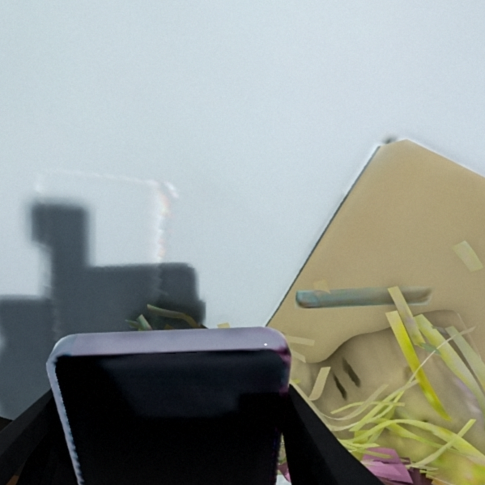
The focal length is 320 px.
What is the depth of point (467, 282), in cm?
20.4
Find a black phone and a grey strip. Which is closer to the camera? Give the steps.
Black phone: pixel (213, 404), depth ≈ 11.0 cm
Grey strip: pixel (376, 293), depth ≈ 20.8 cm
Compare the depths: 11.0 < 20.8
Answer: black phone
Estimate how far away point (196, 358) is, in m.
0.10
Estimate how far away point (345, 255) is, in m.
0.20
